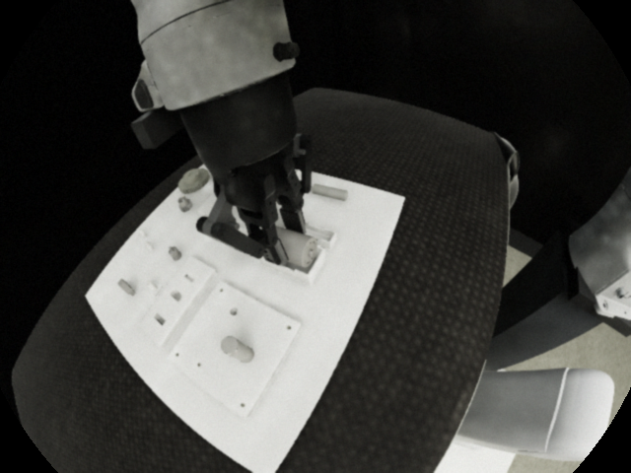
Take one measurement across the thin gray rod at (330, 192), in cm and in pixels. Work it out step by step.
Real size ≈ 5.2 cm
Edges: (312, 188), (347, 196)
Size in pixels = √((347 - 312)² + (196 - 188)²) = 36 px
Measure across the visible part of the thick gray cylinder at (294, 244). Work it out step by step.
Real size ≈ 3.1 cm
Edges: (289, 262), (298, 232)
Size in pixels = √((298 - 289)² + (262 - 232)²) = 31 px
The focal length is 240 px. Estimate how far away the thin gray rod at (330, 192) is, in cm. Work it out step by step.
Depth = focal length · real size / size in pixels = 240 · 5.2 / 36 = 34.7 cm
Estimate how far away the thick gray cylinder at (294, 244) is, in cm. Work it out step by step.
Depth = focal length · real size / size in pixels = 240 · 3.1 / 31 = 24.0 cm
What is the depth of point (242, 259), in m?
0.287
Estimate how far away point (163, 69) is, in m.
0.083
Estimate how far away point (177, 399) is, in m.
0.181
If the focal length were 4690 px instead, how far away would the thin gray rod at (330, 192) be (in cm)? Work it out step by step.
Depth = focal length · real size / size in pixels = 4690 · 5.2 / 36 = 677.4 cm
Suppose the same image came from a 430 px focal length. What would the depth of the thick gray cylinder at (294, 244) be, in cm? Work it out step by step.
Depth = focal length · real size / size in pixels = 430 · 3.1 / 31 = 43.0 cm
